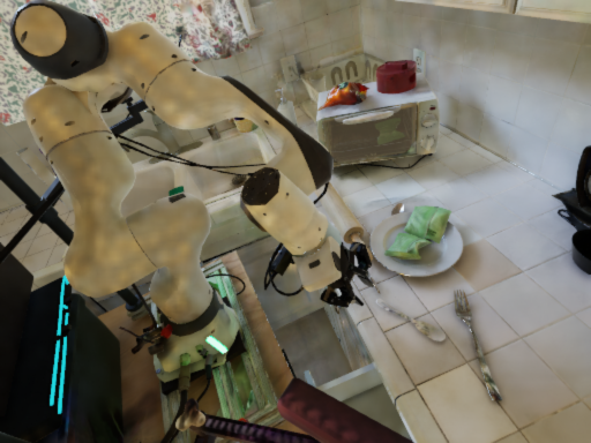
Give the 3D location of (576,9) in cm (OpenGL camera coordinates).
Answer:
(32.0, 24.1, -36.0)

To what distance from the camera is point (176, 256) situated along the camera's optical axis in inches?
22.32

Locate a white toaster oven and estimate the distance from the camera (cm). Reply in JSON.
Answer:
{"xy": [361, 129], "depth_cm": 97.7}

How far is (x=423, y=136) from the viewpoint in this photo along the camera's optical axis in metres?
0.977

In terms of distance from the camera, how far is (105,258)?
0.509 meters

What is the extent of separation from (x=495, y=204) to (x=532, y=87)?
0.978ft

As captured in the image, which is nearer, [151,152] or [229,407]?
[229,407]

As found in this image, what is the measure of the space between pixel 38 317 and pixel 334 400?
2.350 feet

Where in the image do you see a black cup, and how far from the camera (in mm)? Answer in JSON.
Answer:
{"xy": [582, 246], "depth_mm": 675}

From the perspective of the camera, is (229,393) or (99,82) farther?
(229,393)

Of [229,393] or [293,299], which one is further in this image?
[293,299]

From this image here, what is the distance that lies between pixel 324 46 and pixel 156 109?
3.914 feet

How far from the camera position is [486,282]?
67.3cm

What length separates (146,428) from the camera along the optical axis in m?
0.709

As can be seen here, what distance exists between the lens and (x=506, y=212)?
797 mm

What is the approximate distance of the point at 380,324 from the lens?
659 millimetres

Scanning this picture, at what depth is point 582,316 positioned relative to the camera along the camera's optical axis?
581 millimetres

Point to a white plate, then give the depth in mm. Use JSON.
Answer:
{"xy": [382, 234], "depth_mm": 814}

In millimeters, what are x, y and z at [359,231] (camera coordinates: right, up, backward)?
(165, -25, -814)

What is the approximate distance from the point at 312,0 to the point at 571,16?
4.034 feet
